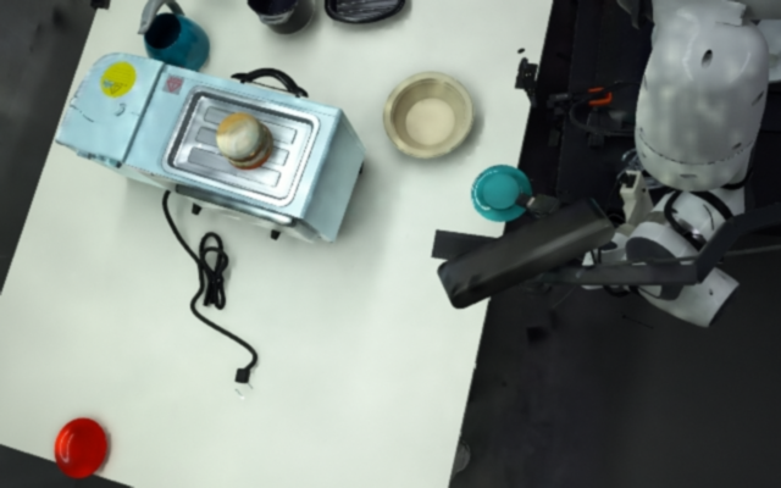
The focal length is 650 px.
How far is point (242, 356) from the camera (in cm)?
113.6
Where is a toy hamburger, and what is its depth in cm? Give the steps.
Pixel: (241, 142)
Edge pixels: (223, 120), (265, 162)
Apparent span = sqrt((265 - 223)^2 + (162 - 120)^2) = 59 px
Actual span: about 8.5 cm
Distance from the camera = focal length * actual span / apparent span = 650 * 8.5 / 59 = 93.6 cm
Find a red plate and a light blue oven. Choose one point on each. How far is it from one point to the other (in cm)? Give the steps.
Red plate: at (87, 436), depth: about 115.1 cm
Light blue oven: at (137, 132), depth: about 103.7 cm
Offset across the image: about 53.5 cm
Depth offset = 115.1 - 103.7 = 11.4 cm
Total distance = sqrt(offset across the image^2 + depth offset^2) = sqrt(53.5^2 + 11.4^2) = 54.7 cm
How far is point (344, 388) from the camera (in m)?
1.09
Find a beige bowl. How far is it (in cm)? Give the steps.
Pixel: (413, 115)
Edge pixels: (396, 146), (460, 82)
Apparent span = sqrt((460 - 396)^2 + (146 - 82)^2) = 91 px
Actual span: about 15.6 cm
Distance from the camera = focal length * actual span / apparent span = 650 * 15.6 / 91 = 111.4 cm
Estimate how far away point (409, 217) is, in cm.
113.4
